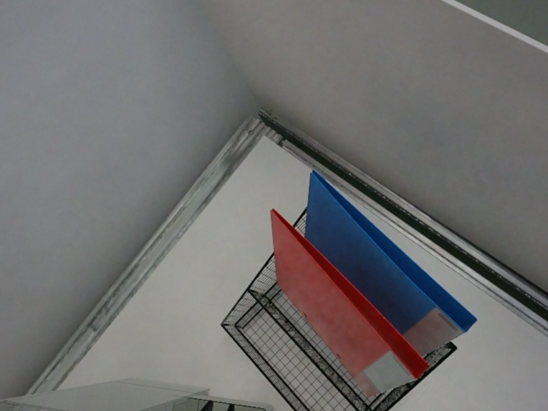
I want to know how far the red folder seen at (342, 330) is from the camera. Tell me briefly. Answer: The red folder seen at (342, 330) sits 0.625m from the camera.
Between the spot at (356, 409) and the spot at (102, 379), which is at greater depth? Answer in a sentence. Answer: As for the spot at (356, 409) and the spot at (102, 379), the farther away is the spot at (102, 379).
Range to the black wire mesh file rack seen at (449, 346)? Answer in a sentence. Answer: The z-distance from the camera to the black wire mesh file rack seen at (449, 346) is 0.624m.
